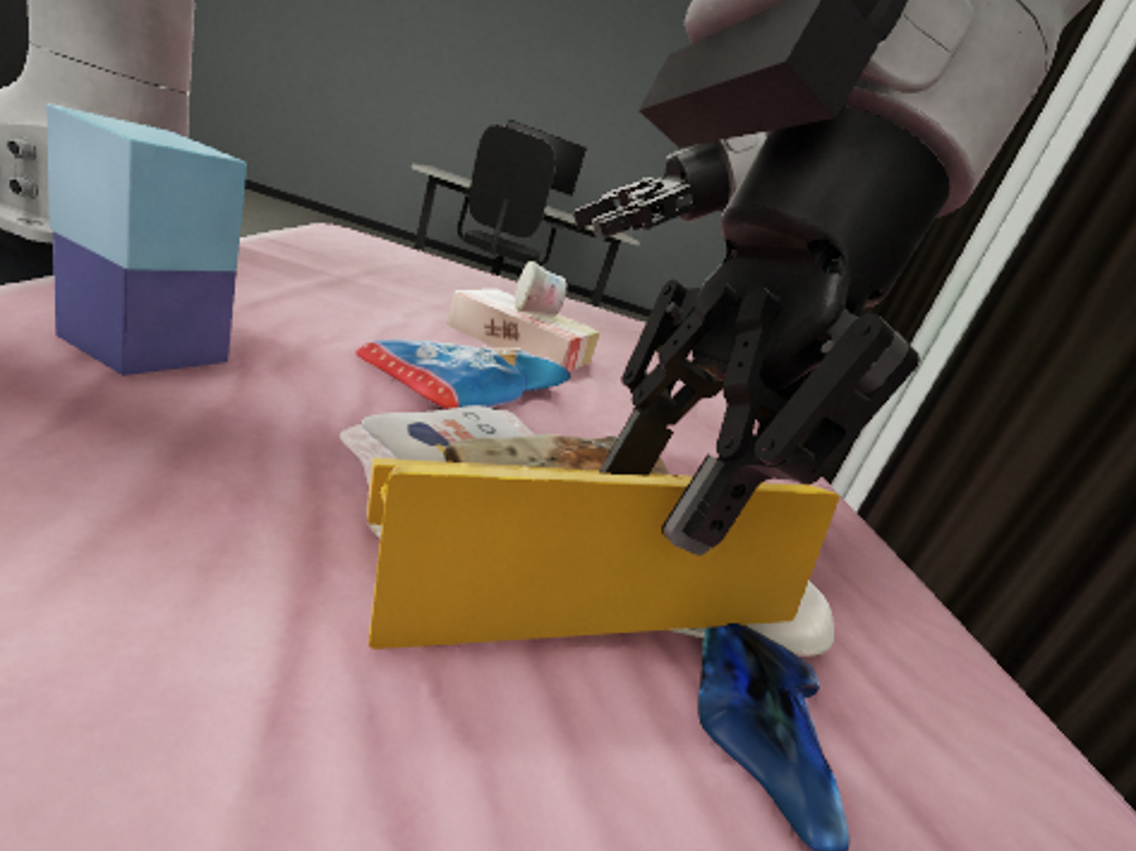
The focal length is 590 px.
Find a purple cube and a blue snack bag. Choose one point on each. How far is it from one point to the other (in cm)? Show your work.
Purple cube: at (109, 315), depth ≈ 35.2 cm
Blue snack bag: at (411, 360), depth ≈ 49.2 cm
Offset in the image plane ≈ 14.2 cm
Depth offset = 49.2 − 35.2 = 14.0 cm
Straight-line distance = √(offset in the image plane² + depth offset²) = √(14.2² + 14.0²) = 19.9 cm
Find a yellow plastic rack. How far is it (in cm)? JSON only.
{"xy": [463, 521], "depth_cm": 22.9}
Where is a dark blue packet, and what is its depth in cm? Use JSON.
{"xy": [772, 739], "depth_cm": 24.5}
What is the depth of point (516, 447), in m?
0.390
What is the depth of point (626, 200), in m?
0.698
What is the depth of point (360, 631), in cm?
24.2
